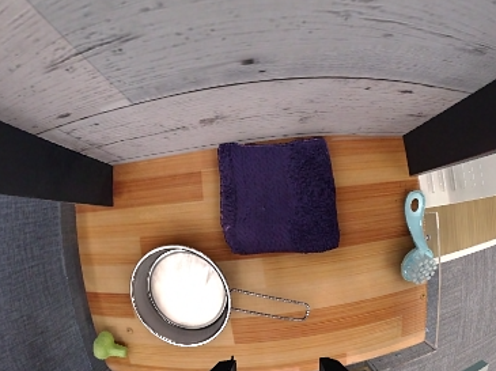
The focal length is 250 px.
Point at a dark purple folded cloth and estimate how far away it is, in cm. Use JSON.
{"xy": [257, 207], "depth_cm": 23.5}
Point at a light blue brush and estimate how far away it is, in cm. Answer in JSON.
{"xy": [417, 268], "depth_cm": 21.9}
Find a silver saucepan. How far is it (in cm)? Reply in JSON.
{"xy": [165, 296], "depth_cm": 22.9}
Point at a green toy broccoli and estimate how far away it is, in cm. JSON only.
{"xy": [102, 348], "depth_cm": 19.5}
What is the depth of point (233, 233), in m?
0.231
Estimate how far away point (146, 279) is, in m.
0.227
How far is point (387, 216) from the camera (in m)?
0.251
